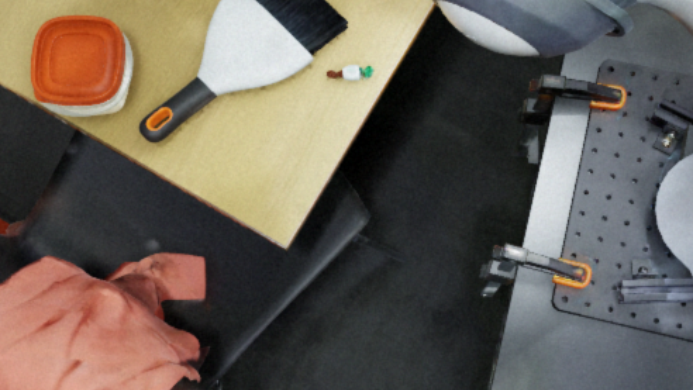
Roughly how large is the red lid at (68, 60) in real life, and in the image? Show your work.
Actual size ≈ 11.4 cm
Opposite edges: (31, 60), (125, 60)
Size in the image = 125 − 31 = 94 px
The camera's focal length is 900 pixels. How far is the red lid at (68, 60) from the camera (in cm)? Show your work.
Distance from the camera = focal length × actual size ÷ size in the image = 900 × 11.4 ÷ 94 = 109.1 cm
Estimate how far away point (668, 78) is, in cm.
104.9
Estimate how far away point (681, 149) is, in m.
1.011
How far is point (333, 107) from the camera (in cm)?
114.3
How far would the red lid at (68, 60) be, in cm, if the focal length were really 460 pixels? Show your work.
Distance from the camera = focal length × actual size ÷ size in the image = 460 × 11.4 ÷ 94 = 55.8 cm
